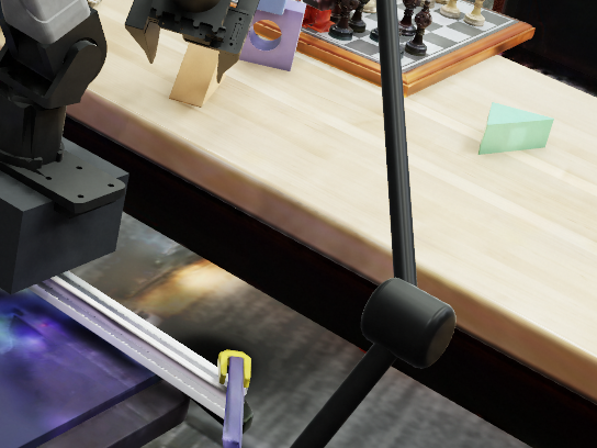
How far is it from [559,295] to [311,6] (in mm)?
590

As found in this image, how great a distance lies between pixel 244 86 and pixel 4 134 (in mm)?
380

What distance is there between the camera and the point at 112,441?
1.229 metres

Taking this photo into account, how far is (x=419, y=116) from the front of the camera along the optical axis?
1649 mm

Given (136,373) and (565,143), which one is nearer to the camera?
(136,373)

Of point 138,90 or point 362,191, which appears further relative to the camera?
point 138,90

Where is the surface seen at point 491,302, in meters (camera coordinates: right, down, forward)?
(0.172, 0.070, 1.299)

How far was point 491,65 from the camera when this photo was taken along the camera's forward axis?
6.094 ft

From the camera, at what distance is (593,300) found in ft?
4.399

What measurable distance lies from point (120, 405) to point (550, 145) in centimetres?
63.5

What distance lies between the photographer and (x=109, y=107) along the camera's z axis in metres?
1.510

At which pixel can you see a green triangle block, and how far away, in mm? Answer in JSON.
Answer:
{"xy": [509, 120], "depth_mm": 1598}

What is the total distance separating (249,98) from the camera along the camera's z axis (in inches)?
62.68

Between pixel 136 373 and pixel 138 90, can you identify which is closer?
pixel 136 373

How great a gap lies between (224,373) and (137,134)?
1.164 feet

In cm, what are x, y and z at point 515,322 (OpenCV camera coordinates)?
(19.2, 8.7, 128.8)

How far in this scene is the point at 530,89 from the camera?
180.8 centimetres

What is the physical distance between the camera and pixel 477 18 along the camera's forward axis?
191.6 centimetres
